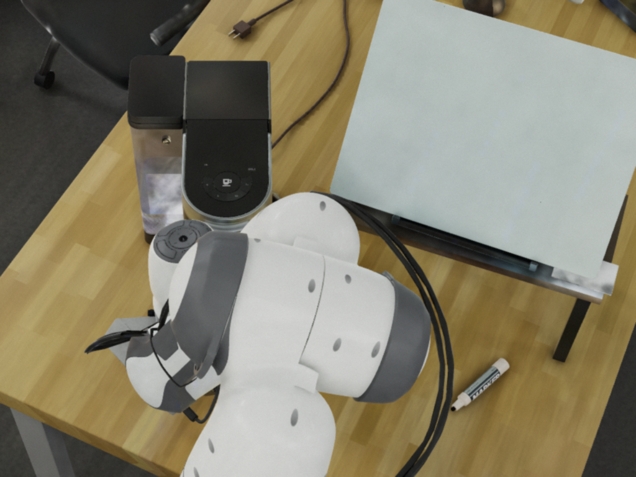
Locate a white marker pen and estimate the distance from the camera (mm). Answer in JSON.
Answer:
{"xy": [495, 372], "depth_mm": 1679}

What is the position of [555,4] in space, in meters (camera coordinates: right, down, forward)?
(0.442, -0.436, 2.158)

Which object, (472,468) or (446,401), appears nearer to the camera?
(446,401)

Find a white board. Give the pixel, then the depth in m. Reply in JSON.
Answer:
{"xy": [484, 92], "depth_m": 1.544}

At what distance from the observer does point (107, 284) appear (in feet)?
5.781

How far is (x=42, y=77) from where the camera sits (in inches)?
113.76

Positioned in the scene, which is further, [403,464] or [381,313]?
[403,464]

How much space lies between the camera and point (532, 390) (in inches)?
66.32

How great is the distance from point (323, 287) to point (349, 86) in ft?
3.763

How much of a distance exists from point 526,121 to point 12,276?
0.805 m

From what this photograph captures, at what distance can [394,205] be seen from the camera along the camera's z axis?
5.257 ft

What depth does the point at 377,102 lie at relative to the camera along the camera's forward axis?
158.3 centimetres

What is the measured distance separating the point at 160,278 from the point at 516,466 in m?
0.606

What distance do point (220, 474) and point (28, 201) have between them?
1.950 m

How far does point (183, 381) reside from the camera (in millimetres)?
1216

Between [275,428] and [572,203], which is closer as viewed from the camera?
[275,428]

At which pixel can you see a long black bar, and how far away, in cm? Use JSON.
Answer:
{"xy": [405, 223], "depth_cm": 159.8}

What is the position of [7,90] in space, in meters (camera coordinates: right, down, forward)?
(-0.782, -0.373, 2.920)

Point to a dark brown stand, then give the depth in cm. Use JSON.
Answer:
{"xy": [490, 263], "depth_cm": 157.7}

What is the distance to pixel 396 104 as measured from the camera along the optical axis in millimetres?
1576

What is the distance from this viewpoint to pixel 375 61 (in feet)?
5.161
